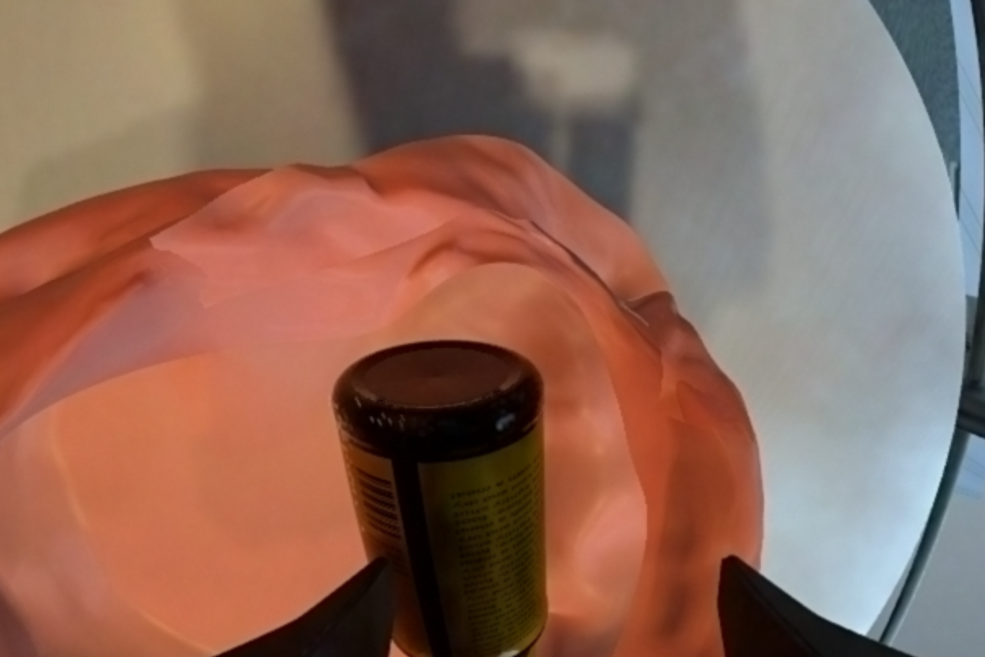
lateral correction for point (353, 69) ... left
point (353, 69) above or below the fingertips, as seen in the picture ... above
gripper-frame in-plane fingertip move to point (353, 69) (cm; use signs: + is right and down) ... -5, -12
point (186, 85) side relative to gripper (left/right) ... left
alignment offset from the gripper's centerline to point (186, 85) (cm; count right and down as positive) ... -9, -11
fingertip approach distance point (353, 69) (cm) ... 2
